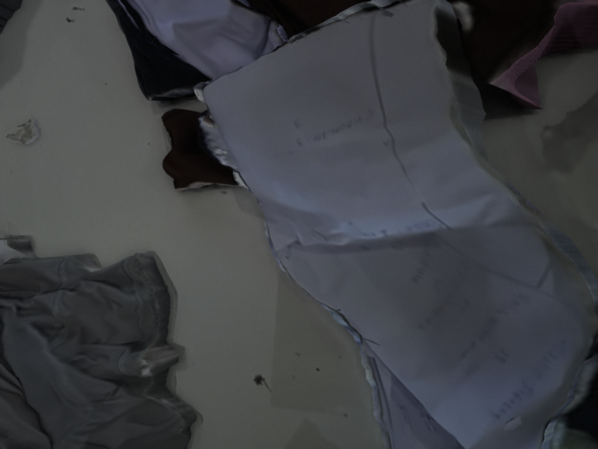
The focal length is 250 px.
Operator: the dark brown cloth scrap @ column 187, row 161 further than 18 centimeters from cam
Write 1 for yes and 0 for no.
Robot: 1
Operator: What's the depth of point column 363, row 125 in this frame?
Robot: The camera sees point column 363, row 125 at a depth of 18.3 centimeters.
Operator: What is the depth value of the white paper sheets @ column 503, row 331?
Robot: The camera sees the white paper sheets @ column 503, row 331 at a depth of 21.0 centimeters.
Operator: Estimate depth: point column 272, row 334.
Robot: The distance from the camera to point column 272, row 334 is 26.2 centimeters.
